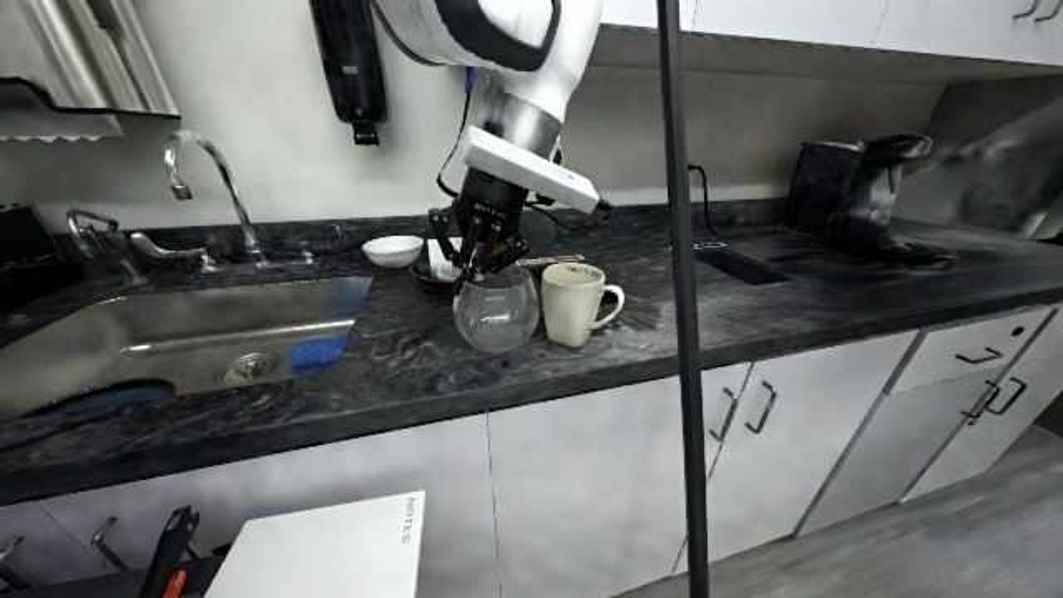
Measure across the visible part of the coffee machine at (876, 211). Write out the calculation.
Actual span: about 31.6 cm
Endpoints: (865, 258), (896, 133)
Span in pixels = sqrt((896 - 865)^2 + (258 - 133)^2) = 129 px
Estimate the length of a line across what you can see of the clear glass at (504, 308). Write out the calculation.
Actual span: about 11.2 cm
Endpoints: (456, 325), (538, 298)
Span in pixels = sqrt((538 - 456)^2 + (325 - 298)^2) = 86 px
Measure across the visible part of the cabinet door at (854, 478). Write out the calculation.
Actual span: about 58.9 cm
Endpoints: (795, 537), (956, 377)
Span in pixels = sqrt((956 - 795)^2 + (537 - 377)^2) = 227 px
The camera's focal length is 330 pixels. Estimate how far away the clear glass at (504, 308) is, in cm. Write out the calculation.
Depth = focal length * actual span / span in pixels = 330 * 11.2 / 86 = 43.0 cm
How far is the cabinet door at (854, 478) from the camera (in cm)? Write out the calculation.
Depth = focal length * actual span / span in pixels = 330 * 58.9 / 227 = 85.6 cm
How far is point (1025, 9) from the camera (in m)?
0.722
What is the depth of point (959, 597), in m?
0.916
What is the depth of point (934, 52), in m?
0.709
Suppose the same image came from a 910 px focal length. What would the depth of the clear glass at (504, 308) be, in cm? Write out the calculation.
Depth = focal length * actual span / span in pixels = 910 * 11.2 / 86 = 118.5 cm
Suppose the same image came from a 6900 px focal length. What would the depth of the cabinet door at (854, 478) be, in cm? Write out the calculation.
Depth = focal length * actual span / span in pixels = 6900 * 58.9 / 227 = 1790.4 cm
